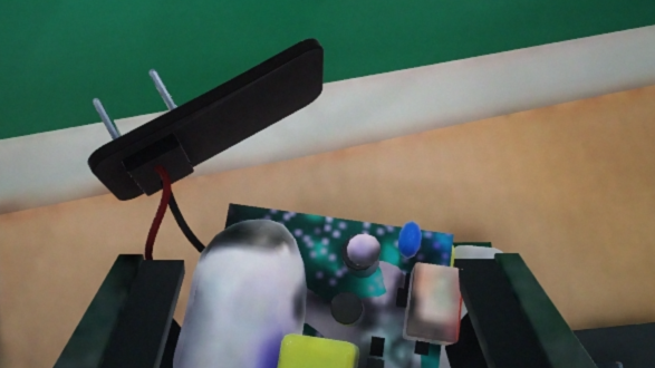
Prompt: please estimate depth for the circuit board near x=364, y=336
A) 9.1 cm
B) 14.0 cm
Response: B) 14.0 cm

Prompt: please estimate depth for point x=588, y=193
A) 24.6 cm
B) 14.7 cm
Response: A) 24.6 cm

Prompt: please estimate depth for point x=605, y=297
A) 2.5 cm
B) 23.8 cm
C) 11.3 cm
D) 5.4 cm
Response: B) 23.8 cm

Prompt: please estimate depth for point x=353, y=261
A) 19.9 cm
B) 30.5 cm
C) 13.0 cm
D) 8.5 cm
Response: C) 13.0 cm

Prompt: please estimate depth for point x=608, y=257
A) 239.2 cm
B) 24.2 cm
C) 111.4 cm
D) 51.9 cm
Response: B) 24.2 cm

